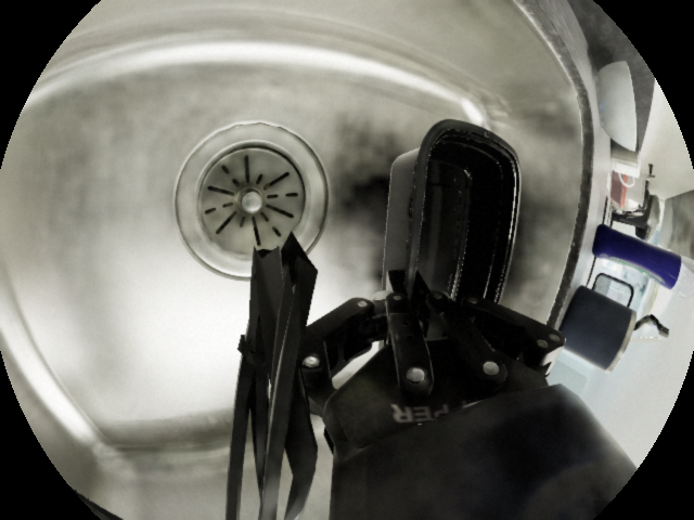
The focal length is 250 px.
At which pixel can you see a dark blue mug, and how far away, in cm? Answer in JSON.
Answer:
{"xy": [606, 333], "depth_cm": 16.3}

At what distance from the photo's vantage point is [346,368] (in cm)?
26.0

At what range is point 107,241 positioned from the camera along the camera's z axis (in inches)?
4.47

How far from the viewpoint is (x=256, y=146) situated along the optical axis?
0.515 ft

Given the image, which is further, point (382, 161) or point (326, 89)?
point (382, 161)

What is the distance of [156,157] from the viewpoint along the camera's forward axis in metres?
0.12

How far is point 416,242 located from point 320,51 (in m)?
0.15

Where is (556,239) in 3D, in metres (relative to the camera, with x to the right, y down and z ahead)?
(0.221, -0.021, 0.194)

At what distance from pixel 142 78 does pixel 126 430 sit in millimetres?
327

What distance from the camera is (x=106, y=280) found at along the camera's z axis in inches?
4.66

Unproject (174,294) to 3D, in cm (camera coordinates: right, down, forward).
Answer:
(-12.9, 2.5, 15.1)

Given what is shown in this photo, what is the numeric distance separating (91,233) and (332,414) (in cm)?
18.9

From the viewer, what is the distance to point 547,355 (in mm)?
72

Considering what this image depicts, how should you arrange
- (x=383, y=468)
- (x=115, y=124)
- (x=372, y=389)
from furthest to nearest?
(x=115, y=124) > (x=372, y=389) > (x=383, y=468)

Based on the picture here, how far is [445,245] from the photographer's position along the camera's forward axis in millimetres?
224

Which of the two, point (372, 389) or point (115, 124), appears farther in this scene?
point (115, 124)

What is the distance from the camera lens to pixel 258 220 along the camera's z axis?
0.19 m

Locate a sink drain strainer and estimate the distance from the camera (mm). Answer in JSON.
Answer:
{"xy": [246, 199], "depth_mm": 166}

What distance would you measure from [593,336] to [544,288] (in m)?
0.10

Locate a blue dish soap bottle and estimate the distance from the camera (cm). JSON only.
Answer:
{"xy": [612, 247], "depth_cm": 21.7}
